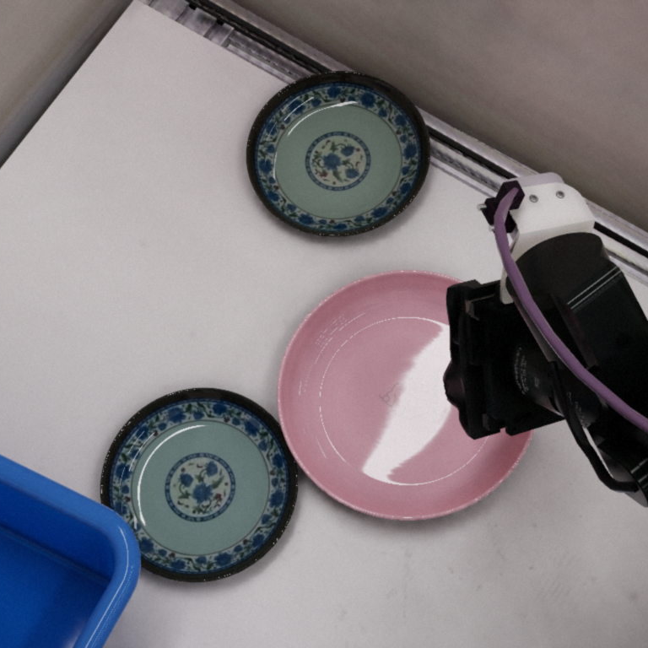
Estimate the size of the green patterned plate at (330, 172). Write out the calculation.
True size: about 15.0 cm
Edge pixels: (246, 153), (430, 153)
Apparent size = 430 - 246 = 184 px
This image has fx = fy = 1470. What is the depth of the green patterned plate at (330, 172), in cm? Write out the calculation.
Depth = focal length * true size / apparent size = 1470 * 15.0 / 184 = 119.8 cm
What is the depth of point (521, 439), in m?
1.11
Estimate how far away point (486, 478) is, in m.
1.11
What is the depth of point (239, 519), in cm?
111.7
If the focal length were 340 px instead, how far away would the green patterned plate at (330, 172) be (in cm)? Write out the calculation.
Depth = focal length * true size / apparent size = 340 * 15.0 / 184 = 27.7 cm
